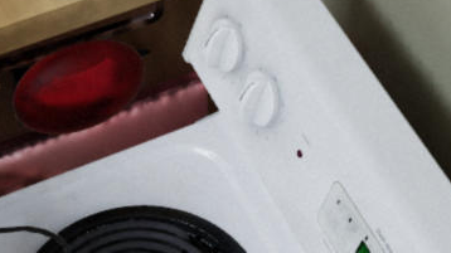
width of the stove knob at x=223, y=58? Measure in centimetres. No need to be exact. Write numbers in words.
Four centimetres
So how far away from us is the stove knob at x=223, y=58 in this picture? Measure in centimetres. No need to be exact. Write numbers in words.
One hundred thirty-seven centimetres
